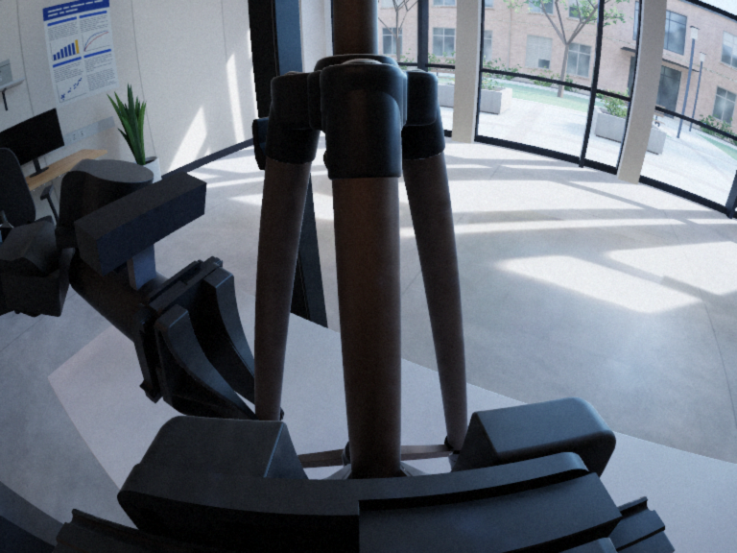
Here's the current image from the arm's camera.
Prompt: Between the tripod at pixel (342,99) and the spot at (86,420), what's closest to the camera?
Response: the tripod at pixel (342,99)

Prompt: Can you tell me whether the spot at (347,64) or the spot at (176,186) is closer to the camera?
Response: the spot at (347,64)

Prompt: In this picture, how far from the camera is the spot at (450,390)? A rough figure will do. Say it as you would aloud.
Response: nine inches

